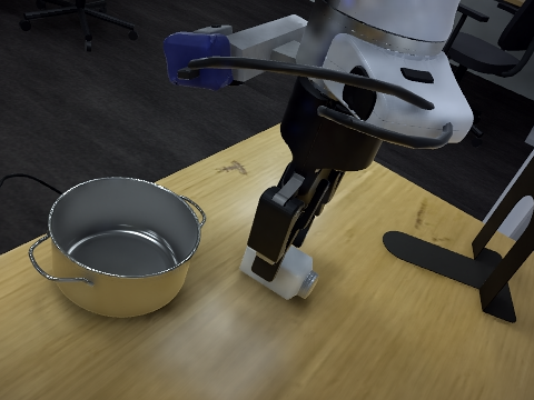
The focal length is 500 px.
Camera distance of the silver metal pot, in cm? ~47.1 centimeters
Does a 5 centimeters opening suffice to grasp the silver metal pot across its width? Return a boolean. false
